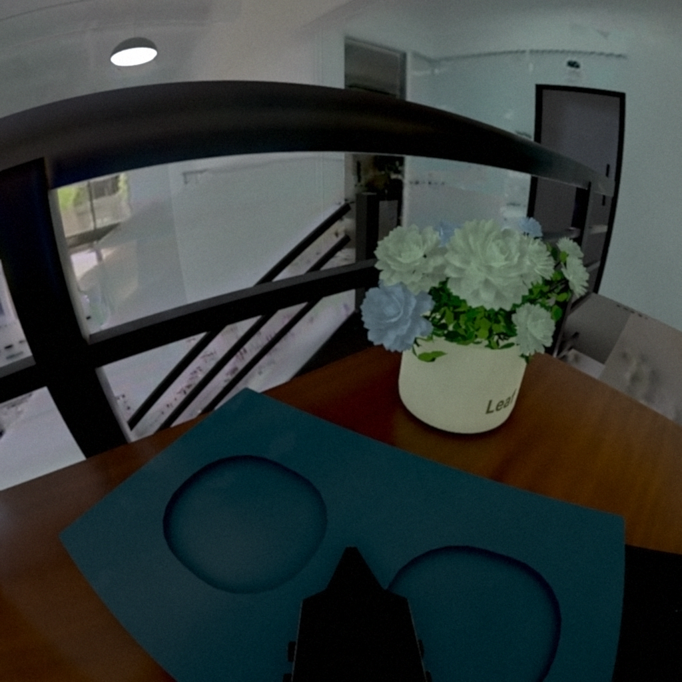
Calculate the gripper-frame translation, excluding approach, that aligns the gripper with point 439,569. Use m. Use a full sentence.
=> The alignment correction needed for point 439,569 in the end effector's frame is 0.037 m to the right and 0.024 m down.
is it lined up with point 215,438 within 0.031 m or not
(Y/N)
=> N
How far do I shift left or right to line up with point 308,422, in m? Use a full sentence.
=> The left/right displacement of point 308,422 relative to the tool tip is 0.022 m to the left.
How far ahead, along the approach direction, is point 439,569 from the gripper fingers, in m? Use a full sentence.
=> The gripper's remaining advance to be level with point 439,569 is 0.012 m.
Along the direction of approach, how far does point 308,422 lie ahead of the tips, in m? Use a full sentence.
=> The axial distance from the jaws to point 308,422 is 0.089 m.
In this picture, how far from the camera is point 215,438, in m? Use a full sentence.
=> The distance between the camera and point 215,438 comes out to 0.176 m.
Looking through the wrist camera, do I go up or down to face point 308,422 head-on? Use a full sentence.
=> For pointing at point 308,422, the required shift in the wrist image is up.
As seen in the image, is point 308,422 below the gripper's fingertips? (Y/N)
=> N.
